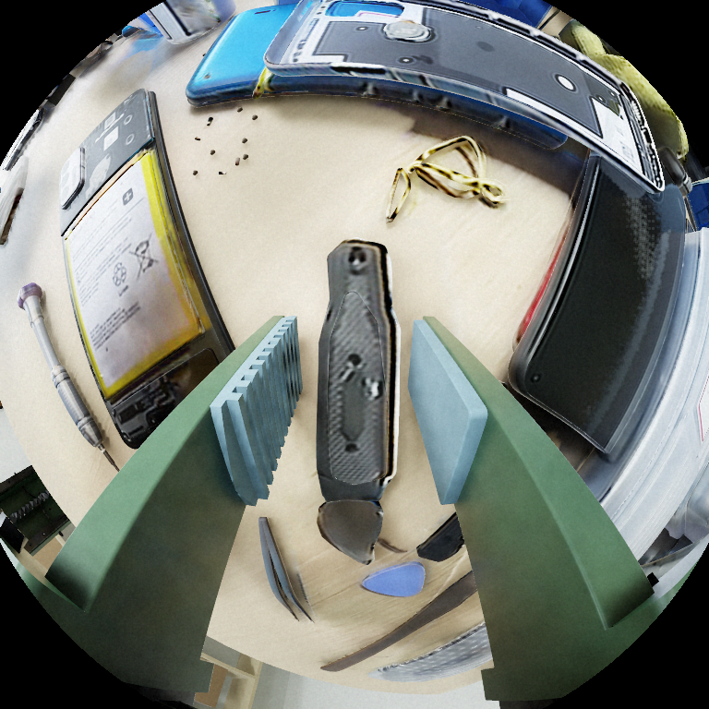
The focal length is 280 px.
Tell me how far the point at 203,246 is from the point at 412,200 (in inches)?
2.83

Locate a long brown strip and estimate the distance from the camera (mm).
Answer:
[438, 606], 106 mm

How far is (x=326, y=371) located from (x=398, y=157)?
0.245 ft

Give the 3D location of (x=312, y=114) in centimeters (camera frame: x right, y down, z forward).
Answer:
(-1.5, -8.7, 7.3)

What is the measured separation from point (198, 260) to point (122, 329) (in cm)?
4.0

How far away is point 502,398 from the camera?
0.124ft

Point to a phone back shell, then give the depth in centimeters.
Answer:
(463, 70), 5.5 centimeters

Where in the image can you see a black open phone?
(119,261)

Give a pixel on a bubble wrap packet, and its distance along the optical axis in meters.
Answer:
(473, 642), 0.107 meters

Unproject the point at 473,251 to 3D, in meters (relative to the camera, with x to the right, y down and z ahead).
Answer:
(0.039, -0.033, 0.080)

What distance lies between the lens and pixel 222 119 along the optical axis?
7.2cm

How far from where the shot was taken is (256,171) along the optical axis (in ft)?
0.251

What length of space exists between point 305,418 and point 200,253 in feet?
0.223

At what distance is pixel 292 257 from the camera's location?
81 mm

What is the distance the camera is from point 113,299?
7.5cm

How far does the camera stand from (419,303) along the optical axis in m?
0.083

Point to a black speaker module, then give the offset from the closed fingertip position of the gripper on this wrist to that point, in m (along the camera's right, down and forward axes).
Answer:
(450, 530), offset (0.039, 0.072, 0.010)

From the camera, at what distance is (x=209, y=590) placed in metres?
0.026

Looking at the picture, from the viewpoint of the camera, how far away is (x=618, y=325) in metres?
0.068

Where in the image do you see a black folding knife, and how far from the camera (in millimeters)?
(345, 423), 81 millimeters

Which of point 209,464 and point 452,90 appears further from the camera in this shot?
point 452,90

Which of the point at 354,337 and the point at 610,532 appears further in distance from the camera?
the point at 354,337

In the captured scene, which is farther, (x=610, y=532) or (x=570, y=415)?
(x=570, y=415)
